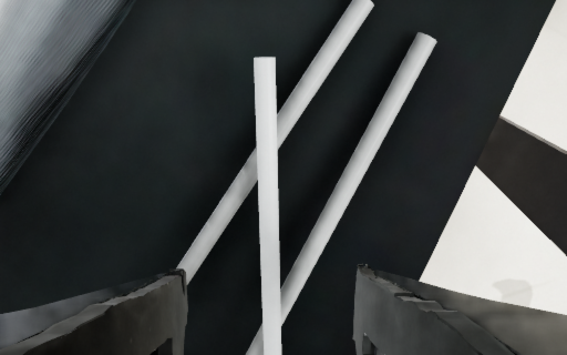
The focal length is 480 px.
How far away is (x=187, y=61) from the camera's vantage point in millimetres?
115

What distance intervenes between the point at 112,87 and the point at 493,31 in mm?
90

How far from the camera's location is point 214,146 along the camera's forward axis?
12.1cm

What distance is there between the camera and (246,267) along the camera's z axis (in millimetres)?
130

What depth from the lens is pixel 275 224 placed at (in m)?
0.106

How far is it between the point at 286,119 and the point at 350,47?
2.2cm

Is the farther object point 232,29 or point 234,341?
point 234,341

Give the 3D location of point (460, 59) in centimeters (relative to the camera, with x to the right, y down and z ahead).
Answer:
(4.0, -2.7, 10.8)

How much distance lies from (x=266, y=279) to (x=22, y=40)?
0.068 metres

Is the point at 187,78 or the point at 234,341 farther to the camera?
the point at 234,341

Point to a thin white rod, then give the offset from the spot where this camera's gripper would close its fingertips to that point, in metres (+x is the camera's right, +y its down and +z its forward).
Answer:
(402, 74), offset (0.029, -0.046, 0.013)

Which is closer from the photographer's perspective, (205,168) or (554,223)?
(205,168)

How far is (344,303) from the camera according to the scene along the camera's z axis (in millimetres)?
130

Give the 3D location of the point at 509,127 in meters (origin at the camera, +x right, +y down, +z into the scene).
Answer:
(0.228, -0.051, 0.483)

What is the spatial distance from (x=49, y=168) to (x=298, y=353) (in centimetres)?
8.5

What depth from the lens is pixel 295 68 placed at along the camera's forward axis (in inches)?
4.44

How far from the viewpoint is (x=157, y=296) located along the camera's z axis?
7.1cm

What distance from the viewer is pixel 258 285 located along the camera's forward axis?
0.430 ft
